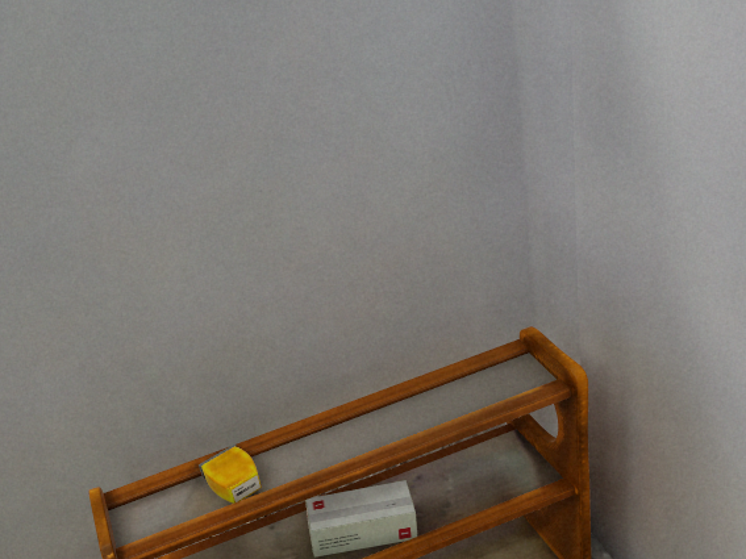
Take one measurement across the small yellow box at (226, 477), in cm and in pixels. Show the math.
Physical span ~ 4.8 cm
Edges: (210, 487), (253, 462)
Span in pixels = sqrt((253 - 210)**2 + (487 - 462)**2) = 50 px
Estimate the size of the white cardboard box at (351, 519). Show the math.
Physical span ~ 11.2 cm
Edges: (309, 527), (414, 509)
Span in pixels = sqrt((414 - 309)**2 + (527 - 509)**2) = 107 px
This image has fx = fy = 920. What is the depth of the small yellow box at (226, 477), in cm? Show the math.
Depth = focal length * physical span / span in pixels = 920 * 4.8 / 50 = 88.3 cm
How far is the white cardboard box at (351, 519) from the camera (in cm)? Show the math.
Depth = focal length * physical span / span in pixels = 920 * 11.2 / 107 = 96.3 cm
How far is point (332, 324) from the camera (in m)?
1.035
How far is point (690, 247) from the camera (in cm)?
76.3
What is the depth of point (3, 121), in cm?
81.9
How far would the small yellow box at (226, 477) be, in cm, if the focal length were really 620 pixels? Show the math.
Depth = focal length * physical span / span in pixels = 620 * 4.8 / 50 = 59.5 cm
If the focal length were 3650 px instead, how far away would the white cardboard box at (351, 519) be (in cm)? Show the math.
Depth = focal length * physical span / span in pixels = 3650 * 11.2 / 107 = 382.1 cm
